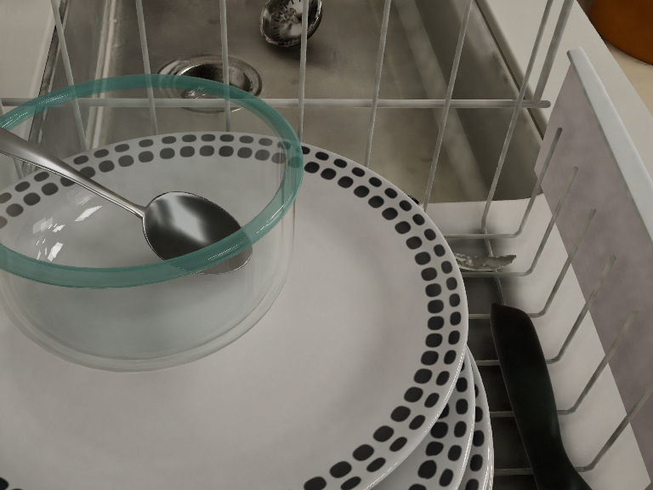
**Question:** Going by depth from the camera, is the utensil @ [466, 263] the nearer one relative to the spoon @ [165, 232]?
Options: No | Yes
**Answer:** No

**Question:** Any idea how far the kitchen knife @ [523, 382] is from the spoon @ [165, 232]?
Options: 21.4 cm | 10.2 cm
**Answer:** 21.4 cm

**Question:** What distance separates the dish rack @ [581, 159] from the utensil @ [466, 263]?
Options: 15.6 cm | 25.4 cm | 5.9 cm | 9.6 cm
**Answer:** 9.6 cm

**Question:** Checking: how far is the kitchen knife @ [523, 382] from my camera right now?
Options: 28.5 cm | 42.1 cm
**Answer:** 42.1 cm

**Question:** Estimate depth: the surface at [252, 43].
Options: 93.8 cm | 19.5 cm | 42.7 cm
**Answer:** 93.8 cm

